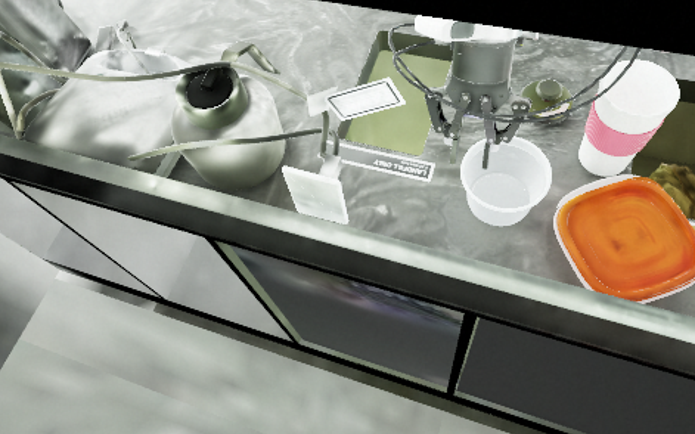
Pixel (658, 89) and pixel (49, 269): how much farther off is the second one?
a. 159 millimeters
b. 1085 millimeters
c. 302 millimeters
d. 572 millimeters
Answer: b.
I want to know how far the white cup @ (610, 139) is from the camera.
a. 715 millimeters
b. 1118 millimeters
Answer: a.
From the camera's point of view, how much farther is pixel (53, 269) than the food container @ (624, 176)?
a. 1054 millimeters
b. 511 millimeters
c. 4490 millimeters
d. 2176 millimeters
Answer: a.
